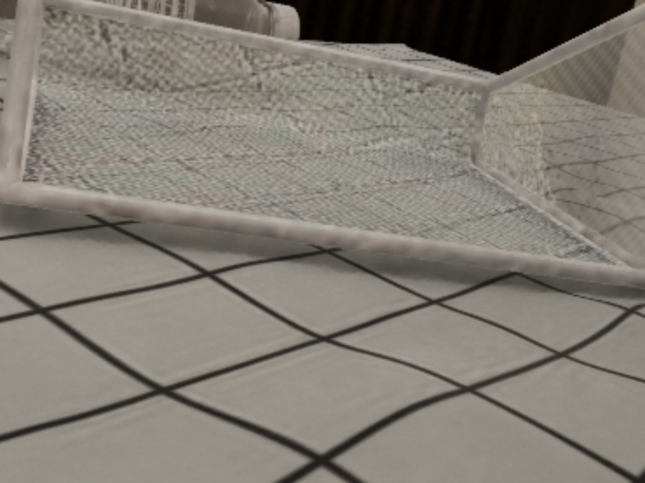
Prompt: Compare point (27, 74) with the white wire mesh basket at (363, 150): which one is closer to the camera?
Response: point (27, 74)

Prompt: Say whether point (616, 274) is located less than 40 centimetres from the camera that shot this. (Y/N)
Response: Y

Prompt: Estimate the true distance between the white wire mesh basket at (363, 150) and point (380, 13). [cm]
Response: approx. 59.0 centimetres

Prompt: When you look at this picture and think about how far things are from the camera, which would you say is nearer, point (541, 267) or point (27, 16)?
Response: point (27, 16)

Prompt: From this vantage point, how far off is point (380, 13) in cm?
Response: approx. 94.2 centimetres

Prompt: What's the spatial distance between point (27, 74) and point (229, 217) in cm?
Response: approx. 6.2 centimetres

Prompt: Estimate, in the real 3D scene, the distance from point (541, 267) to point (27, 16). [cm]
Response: approx. 15.8 centimetres

